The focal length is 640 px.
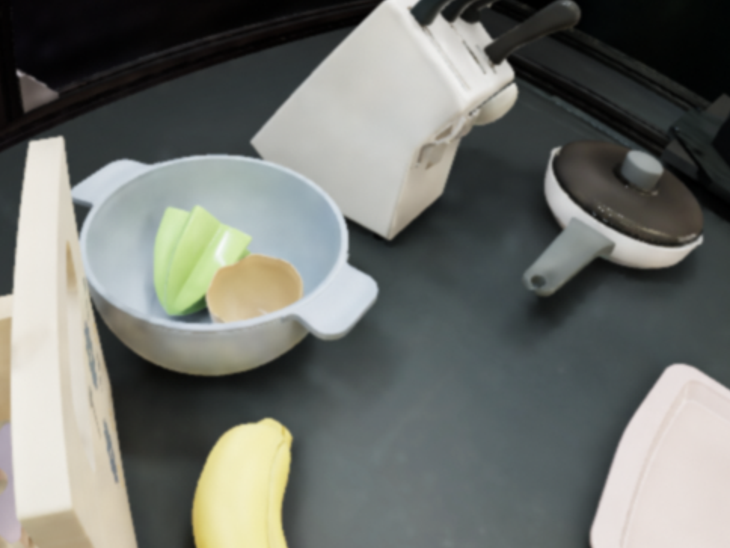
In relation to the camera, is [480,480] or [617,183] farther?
[617,183]

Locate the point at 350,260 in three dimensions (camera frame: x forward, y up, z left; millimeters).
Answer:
(357, 8, 8)

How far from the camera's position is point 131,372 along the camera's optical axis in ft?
0.916

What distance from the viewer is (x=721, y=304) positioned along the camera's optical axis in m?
0.393

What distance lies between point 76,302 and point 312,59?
41.2 cm

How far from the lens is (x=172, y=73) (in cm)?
48.6

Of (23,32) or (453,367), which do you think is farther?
(23,32)

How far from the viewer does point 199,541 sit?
0.651 feet

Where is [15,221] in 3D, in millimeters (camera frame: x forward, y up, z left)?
(344, 38, 207)

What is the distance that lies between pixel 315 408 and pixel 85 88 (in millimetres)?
309

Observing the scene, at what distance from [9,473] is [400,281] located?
0.220m

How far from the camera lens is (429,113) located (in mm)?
308

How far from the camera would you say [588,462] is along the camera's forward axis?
27.9cm

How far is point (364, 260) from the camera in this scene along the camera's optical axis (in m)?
0.359

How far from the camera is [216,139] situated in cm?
43.0

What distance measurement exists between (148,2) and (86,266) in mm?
297
